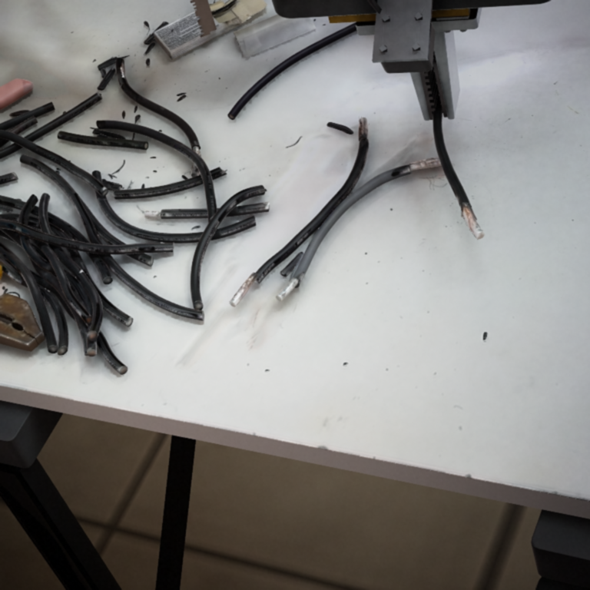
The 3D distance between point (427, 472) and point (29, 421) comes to 223 millimeters.
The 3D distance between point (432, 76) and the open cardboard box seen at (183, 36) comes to 209 millimeters.
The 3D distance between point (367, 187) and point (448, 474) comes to 190 millimeters.
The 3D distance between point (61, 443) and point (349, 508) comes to 378 millimeters.
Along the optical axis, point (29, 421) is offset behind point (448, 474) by 108 millimeters.
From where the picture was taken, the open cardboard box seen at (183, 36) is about 898 millimeters away.
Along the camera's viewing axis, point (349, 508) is 1542 millimeters out.
